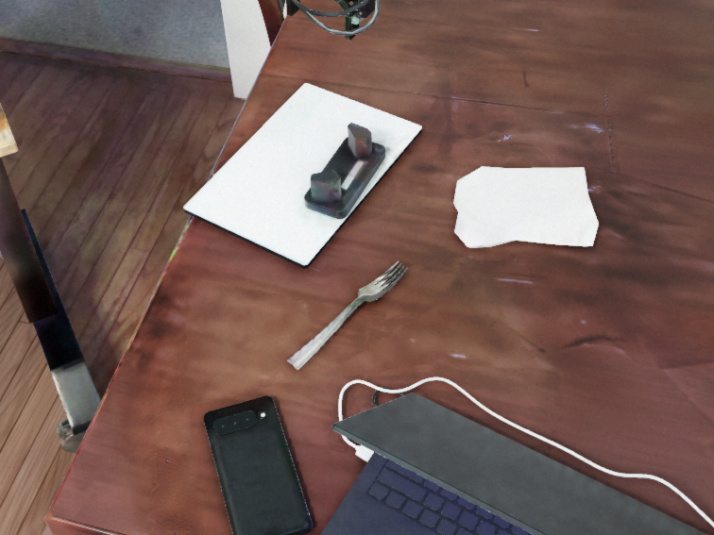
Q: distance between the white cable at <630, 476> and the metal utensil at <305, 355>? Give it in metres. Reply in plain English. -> The 3D distance between the white cable at <630, 476> and the metal utensil at <305, 355> comes to 0.37 m.
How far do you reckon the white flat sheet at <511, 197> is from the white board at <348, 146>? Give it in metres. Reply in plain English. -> The real-world distance between the white flat sheet at <511, 197> and the white board at <348, 146> is approximately 0.23 m.
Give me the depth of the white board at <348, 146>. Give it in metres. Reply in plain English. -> The white board at <348, 146> appears at a camera distance of 1.38 m.
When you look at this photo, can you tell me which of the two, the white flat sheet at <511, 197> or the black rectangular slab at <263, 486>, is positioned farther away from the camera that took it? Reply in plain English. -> Of the pair the white flat sheet at <511, 197> and the black rectangular slab at <263, 486>, the one farther out is the white flat sheet.
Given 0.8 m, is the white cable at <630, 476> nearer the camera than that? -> no
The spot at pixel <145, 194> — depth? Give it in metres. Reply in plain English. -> Judging by eye, the spot at pixel <145, 194> is 2.42 m from the camera.
